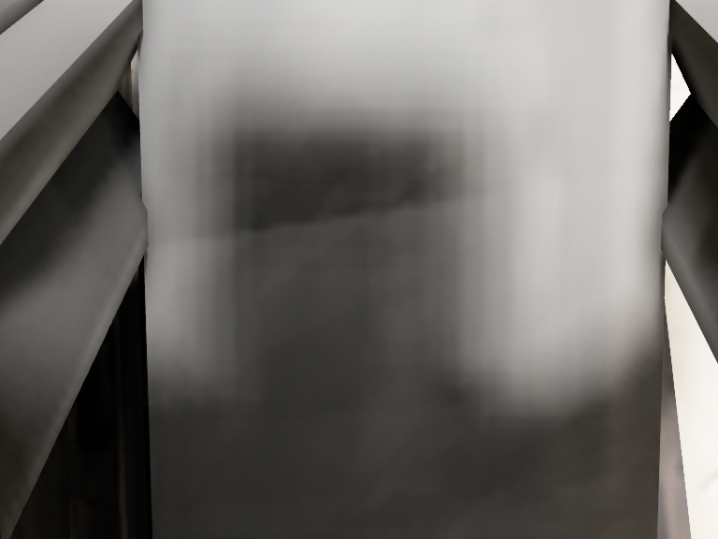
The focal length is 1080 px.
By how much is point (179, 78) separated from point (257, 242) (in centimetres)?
1.6

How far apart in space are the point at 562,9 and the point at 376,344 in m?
0.04

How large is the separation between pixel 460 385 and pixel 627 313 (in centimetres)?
1.7

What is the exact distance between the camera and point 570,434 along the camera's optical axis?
10.1cm

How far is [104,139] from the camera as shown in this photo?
0.323 feet

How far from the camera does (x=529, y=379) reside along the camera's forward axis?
0.329ft

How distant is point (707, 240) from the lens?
3.45 inches

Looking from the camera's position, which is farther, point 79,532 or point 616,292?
point 79,532

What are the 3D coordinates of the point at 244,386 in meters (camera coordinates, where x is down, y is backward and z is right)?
(0.011, -0.101, -0.011)

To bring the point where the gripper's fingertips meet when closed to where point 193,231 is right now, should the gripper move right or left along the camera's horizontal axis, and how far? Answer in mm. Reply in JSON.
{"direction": "left", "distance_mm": 20}

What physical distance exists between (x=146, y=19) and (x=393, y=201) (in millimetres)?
27

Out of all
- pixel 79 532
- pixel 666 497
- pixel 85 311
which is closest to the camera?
pixel 85 311

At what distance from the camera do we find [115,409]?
0.16 meters

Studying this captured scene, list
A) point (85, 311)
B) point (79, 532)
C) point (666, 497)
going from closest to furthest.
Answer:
point (85, 311), point (79, 532), point (666, 497)

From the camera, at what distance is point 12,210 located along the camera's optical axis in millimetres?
72

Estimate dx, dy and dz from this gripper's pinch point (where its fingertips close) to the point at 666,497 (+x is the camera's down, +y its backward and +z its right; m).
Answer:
(0.068, -0.123, 0.062)

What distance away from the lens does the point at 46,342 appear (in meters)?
0.07

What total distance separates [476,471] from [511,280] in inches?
0.73

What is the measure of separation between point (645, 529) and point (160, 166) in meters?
0.06

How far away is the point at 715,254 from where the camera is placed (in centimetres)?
8.5

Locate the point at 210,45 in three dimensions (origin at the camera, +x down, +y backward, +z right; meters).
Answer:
(-0.020, -0.097, -0.013)

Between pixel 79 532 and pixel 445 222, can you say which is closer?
pixel 445 222

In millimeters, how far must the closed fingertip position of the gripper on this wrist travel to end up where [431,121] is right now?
11

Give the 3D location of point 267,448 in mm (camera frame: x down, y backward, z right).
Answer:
(17, -102, -9)

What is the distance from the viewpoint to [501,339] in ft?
0.33

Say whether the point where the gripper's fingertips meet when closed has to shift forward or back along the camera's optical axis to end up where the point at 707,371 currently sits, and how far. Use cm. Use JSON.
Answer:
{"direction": "forward", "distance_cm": 13.4}

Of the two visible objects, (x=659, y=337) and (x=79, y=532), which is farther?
(x=79, y=532)
